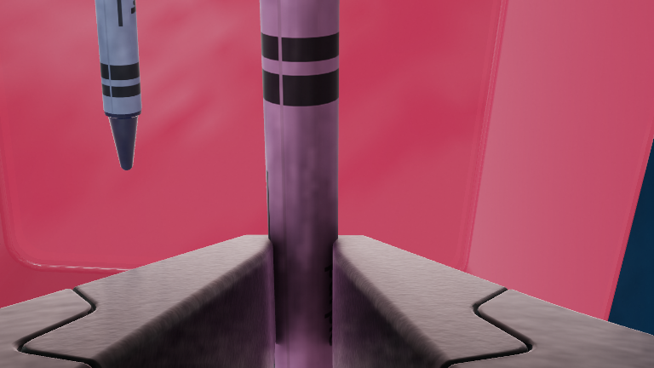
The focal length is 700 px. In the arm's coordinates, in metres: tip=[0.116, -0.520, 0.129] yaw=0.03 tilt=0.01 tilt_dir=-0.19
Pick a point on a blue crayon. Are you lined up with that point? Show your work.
Blue crayon: at (114, 75)
Where the gripper would land: (312, 103)
Error right in the picture ≈ -0.043 m
Error up in the picture ≈ 0.006 m
Picture right, in the arm's axes = (cos(yaw), sin(yaw)) = (cos(0.03), sin(0.03)) = (1.000, 0.030)
Picture up, in the arm's axes = (-sin(yaw), cos(yaw)) = (-0.030, 1.000)
Move = error right × picture right + error up × picture up = -0.043 × (1.000, 0.030) + 0.006 × (-0.030, 1.000) = (-0.043, 0.005) m
New position = tip + move = (0.116, -0.520) + (-0.043, 0.005) = (0.073, -0.515) m
Distance to move = √((-0.043)² + 0.005²) = 0.043 m
Lined up (within 0.02 m)? 0.043 ≥ 0.02, so no
